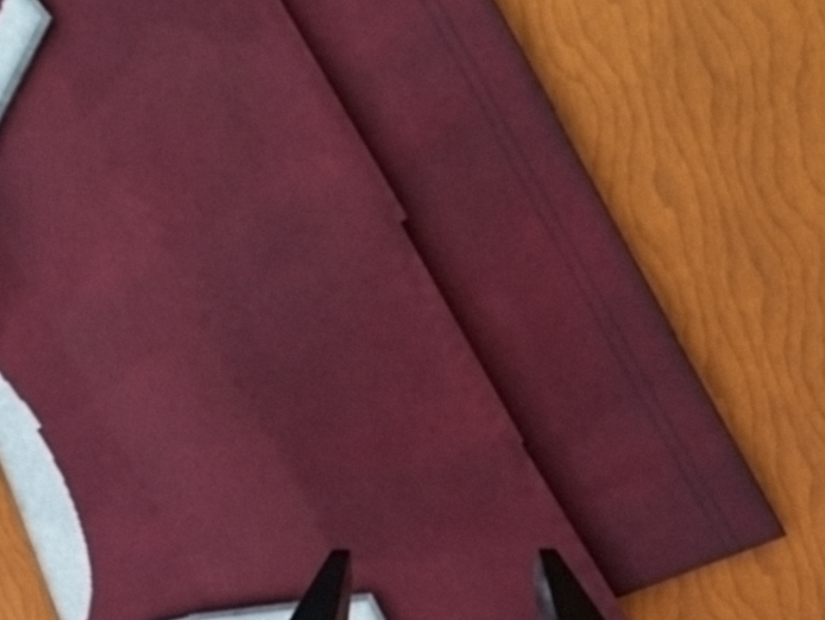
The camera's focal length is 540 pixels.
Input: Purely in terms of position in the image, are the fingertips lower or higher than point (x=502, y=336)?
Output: Lower.
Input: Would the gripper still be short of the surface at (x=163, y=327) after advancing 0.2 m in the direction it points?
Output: Nope.
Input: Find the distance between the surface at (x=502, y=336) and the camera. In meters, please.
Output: 0.179 m.
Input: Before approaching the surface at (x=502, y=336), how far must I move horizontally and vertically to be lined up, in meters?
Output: 0.022 m right, 0.003 m up.
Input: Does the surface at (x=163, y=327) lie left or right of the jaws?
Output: Left.
